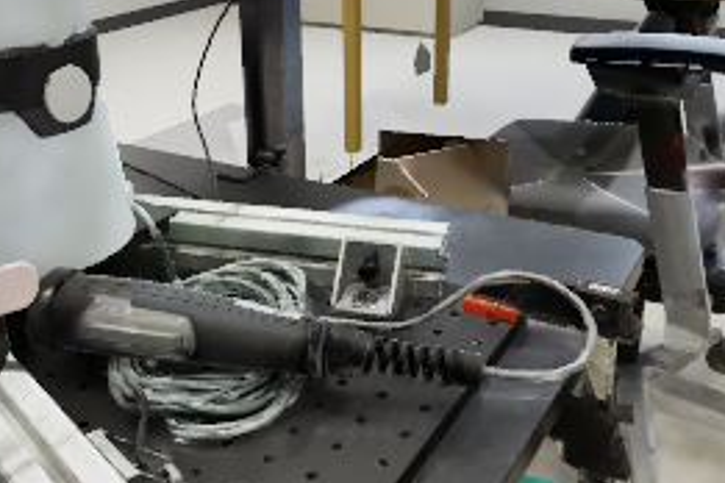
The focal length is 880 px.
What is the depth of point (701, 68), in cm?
103.0
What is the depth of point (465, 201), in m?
1.082
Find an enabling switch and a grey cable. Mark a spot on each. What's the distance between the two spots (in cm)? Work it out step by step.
Enabling switch: pixel (98, 315), depth ≈ 48.2 cm
Grey cable: pixel (206, 392), depth ≈ 47.3 cm
Difference across the image ≈ 7.2 cm
Depth difference = 48.2 − 47.3 = 0.9 cm
Total distance = √(difference across the image² + depth difference²) = √(7.2² + 0.9²) = 7.3 cm
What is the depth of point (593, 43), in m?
1.102
